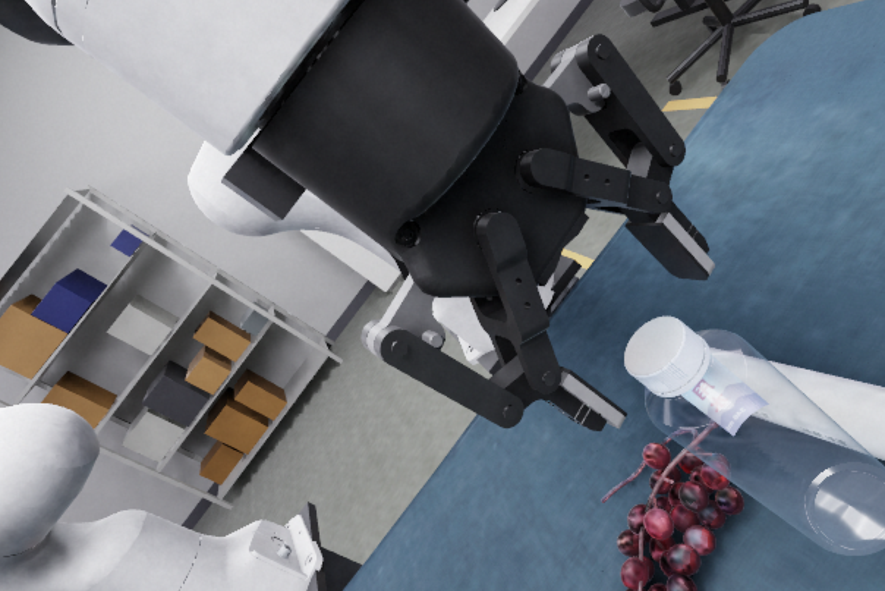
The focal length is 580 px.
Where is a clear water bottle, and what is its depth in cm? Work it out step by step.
Position in the image: (769, 464)
Edge pixels: (745, 491), (820, 408)
Span in pixels = √((820 - 745)² + (491 - 408)²) = 112 px
Real span ≈ 5.2 cm
Depth = focal length · real span / span in pixels = 580 · 5.2 / 112 = 26.9 cm
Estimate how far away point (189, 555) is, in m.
0.652
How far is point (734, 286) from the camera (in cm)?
49.2
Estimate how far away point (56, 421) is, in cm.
57.0
